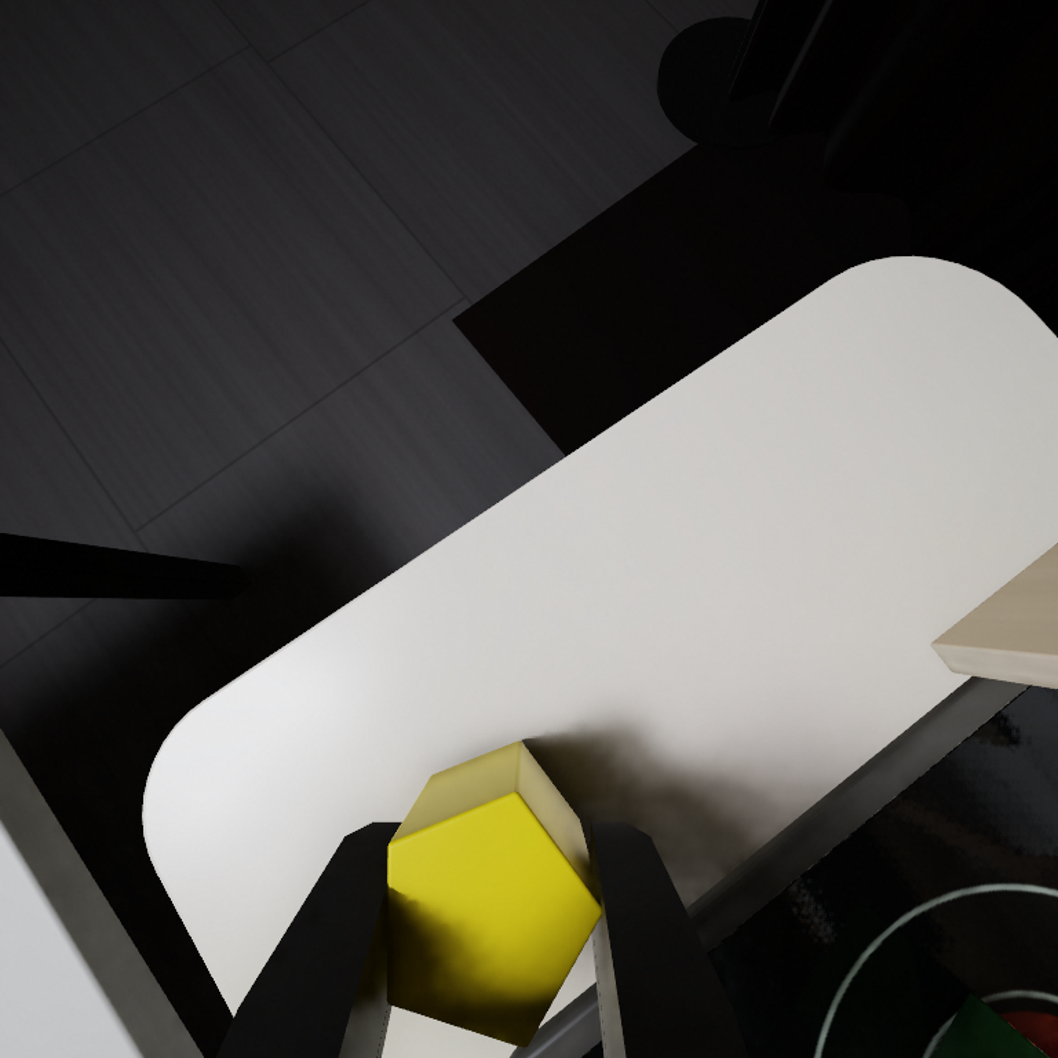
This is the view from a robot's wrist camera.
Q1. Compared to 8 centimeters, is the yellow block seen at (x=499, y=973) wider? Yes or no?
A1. no

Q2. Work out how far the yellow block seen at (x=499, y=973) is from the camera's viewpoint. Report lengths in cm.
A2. 8.4 centimeters

